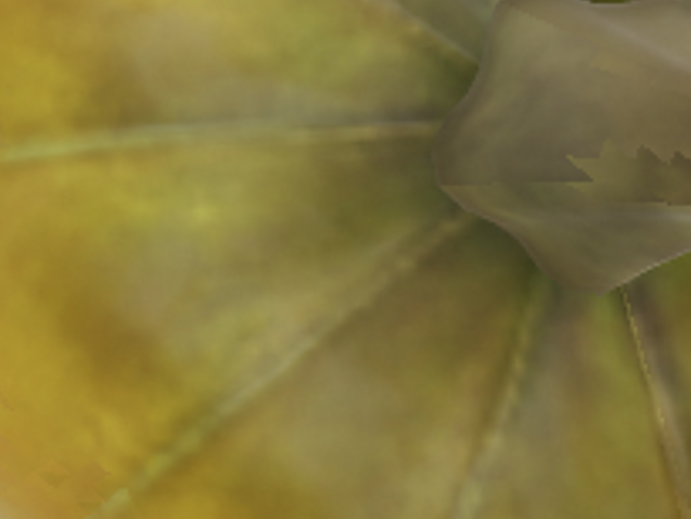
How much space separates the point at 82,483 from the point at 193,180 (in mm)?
17

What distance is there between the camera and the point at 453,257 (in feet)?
0.376

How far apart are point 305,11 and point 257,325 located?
1.5cm

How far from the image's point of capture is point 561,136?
10.6cm

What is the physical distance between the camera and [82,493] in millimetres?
118

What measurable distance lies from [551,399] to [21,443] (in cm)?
2.7

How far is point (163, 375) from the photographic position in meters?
0.111

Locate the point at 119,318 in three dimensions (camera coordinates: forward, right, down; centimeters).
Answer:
(11.1, -1.1, 0.3)

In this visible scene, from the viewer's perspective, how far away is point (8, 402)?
4.56 inches

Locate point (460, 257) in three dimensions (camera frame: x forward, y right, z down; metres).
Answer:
(0.115, 0.006, 0.000)

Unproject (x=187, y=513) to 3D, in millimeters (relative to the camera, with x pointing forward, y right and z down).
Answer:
(114, -8, 12)

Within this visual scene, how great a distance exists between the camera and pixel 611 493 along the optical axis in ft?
0.367

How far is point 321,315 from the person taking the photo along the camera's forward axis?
0.112m

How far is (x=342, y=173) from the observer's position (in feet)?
0.370

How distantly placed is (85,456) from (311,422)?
0.040 feet

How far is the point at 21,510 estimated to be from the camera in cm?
12.2
